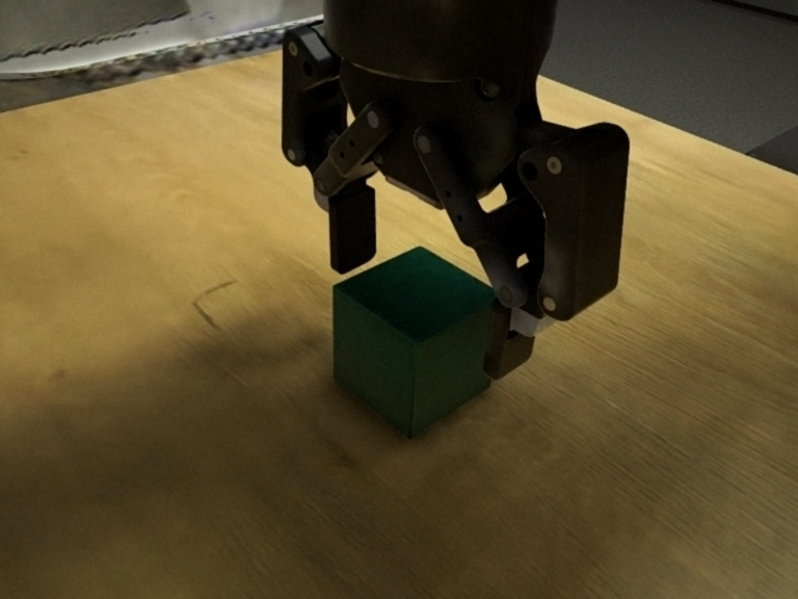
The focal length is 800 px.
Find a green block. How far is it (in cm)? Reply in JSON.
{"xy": [386, 324], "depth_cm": 30.6}
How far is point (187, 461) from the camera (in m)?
0.313
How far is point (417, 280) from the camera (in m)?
0.330
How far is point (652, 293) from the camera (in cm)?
41.8
